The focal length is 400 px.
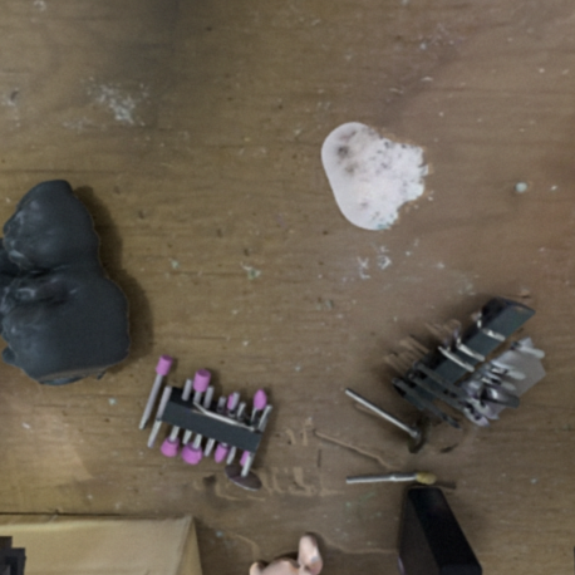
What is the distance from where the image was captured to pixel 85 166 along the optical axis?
0.162 meters

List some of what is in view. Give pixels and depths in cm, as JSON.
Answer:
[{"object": "burrs", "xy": [491, 392], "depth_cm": 19.7}]

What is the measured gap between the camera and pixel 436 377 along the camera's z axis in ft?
0.604

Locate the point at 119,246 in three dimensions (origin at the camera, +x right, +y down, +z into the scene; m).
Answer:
(-0.075, -0.019, 0.174)

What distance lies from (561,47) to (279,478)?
23.5cm

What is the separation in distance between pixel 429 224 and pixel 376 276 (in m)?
0.033

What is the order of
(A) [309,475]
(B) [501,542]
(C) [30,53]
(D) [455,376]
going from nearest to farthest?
(C) [30,53] < (D) [455,376] < (A) [309,475] < (B) [501,542]

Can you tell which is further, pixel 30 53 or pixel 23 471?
pixel 23 471

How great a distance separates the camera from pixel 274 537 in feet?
0.769

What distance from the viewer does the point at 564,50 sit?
0.159 metres

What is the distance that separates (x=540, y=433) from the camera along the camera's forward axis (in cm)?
22.1

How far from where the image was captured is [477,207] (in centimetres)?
17.9

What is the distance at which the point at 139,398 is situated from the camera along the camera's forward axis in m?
0.201

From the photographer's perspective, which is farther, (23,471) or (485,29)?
(23,471)

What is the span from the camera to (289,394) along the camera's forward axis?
0.205m

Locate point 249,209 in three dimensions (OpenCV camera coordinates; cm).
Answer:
(-1.7, -3.5, 17.2)

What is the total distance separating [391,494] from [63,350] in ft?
0.588

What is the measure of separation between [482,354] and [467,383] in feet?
0.074
